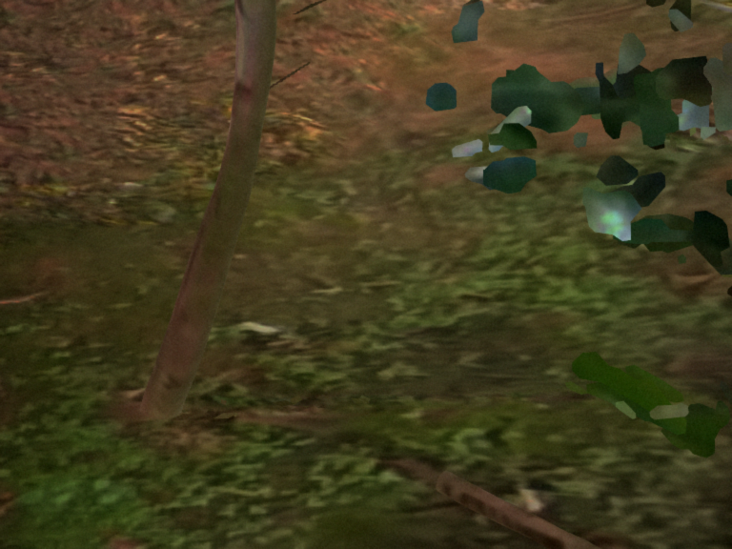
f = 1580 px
The thick brown pole at column 172, row 357 has a depth from the camera of one hundred seventy-three centimetres.
The distance between the lens and the thin brown stick at column 503, row 516 is one hundred sixty-six centimetres.
Of the spot at pixel column 158, row 382 and the spot at pixel column 267, row 62, the one sitting further away is the spot at pixel column 158, row 382.
The distance separating the thin brown stick at column 503, row 516 and the thick brown pole at column 172, row 357 is roughly forty centimetres.
The image puts the spot at pixel column 508, row 526 at a depth of one hundred sixty-six centimetres.
